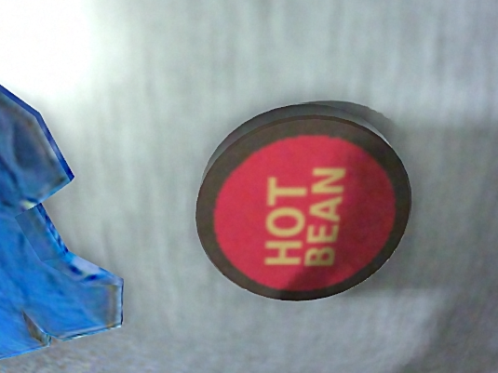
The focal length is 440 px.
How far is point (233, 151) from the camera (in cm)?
13.1
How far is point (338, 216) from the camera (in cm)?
13.7
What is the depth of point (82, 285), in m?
0.155
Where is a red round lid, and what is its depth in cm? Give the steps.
Position in the image: (341, 211)
Edges: (196, 202), (411, 202)
Size in pixels = 411 - 196 = 215 px
Physical size ≈ 7.0 cm
Depth = focal length · physical size / size in pixels = 440 · 7.0 / 215 = 14.3 cm
